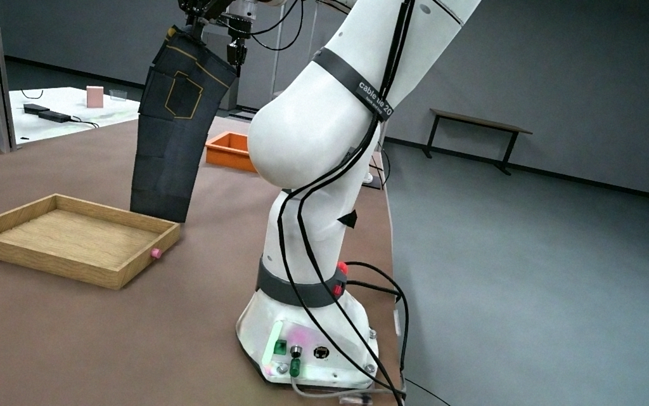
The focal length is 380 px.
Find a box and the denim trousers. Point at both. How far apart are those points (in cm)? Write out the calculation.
Box: at (120, 248), depth: about 77.2 cm
Denim trousers: at (182, 136), depth: about 80.2 cm
Gap across the image: about 26.2 cm
Depth gap = 80.2 - 77.2 = 3.0 cm
Distance = sqrt(gap across the image^2 + depth gap^2) = sqrt(26.2^2 + 3.0^2) = 26.4 cm
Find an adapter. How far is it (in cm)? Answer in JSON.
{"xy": [42, 115], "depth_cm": 154.9}
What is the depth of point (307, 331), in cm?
52.7
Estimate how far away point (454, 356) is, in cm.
176.2
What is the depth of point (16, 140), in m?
1.26
